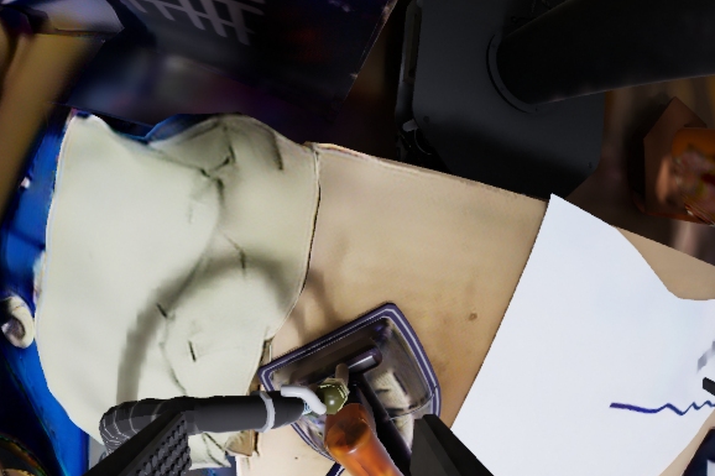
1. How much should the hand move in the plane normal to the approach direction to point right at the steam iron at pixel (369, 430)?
Right by 1.4 inches / down by 1.9 inches.
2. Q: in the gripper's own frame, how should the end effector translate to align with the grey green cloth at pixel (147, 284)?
Left by 5.3 inches / up by 1.6 inches.
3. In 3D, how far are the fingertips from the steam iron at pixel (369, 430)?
~4.5 inches.
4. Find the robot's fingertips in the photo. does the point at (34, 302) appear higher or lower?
Higher.
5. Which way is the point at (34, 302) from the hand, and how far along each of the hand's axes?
Left by 13.7 inches / up by 0.3 inches / forward by 9.2 inches.
